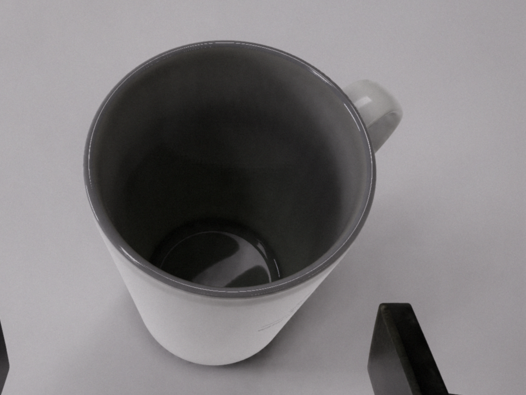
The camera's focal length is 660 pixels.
What gripper opening do I need for the white cup? Tell me briefly.

Close to 3.1 inches.

Where along the depth axis is the white cup, counting from the camera? Tell me briefly.

Approximately 10.4 inches.

